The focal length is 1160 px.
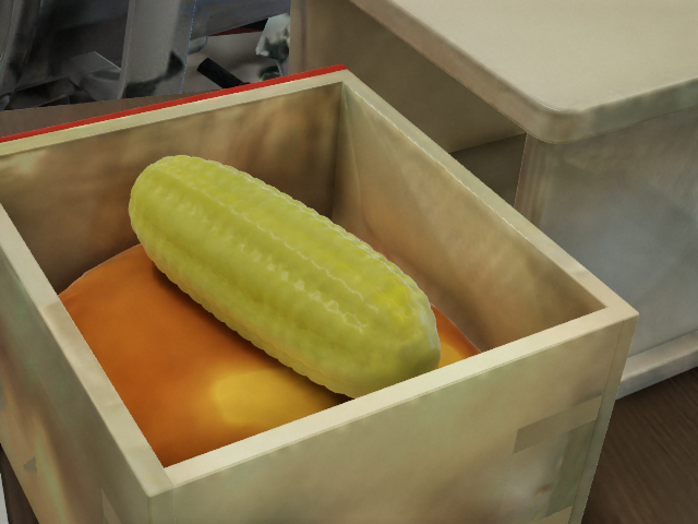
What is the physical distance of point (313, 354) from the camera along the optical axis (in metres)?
0.248

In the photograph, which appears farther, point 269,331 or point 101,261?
point 101,261

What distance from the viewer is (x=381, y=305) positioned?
244 millimetres

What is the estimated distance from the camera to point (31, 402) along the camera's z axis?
27.1 centimetres

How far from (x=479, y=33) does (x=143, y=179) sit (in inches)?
3.81

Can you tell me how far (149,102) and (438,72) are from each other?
0.132 metres

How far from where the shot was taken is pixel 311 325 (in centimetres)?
24.7

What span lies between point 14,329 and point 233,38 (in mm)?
1875

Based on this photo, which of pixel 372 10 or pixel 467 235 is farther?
pixel 372 10

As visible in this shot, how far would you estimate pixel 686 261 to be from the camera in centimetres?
35.0

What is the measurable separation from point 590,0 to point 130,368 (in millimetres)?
167

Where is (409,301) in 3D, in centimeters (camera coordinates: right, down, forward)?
(1.3, 0.8, 24.8)

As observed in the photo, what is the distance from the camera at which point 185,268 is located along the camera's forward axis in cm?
26.8

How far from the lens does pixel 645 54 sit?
0.303 meters

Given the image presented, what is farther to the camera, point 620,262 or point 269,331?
point 620,262

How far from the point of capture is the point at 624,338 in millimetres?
254

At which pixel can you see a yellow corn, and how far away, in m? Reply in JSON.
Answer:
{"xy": [349, 330], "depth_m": 0.243}

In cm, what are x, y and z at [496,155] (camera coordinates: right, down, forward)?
(5.8, -4.2, 45.7)
